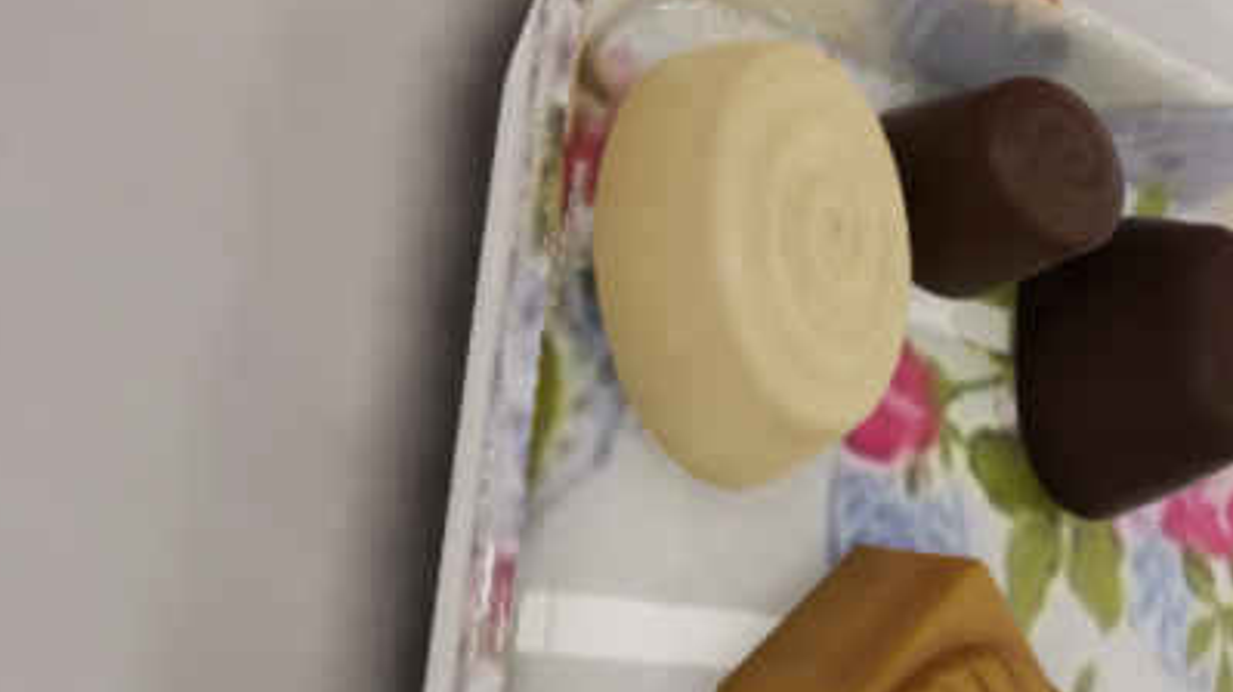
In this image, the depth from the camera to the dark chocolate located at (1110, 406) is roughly thirteen centimetres.
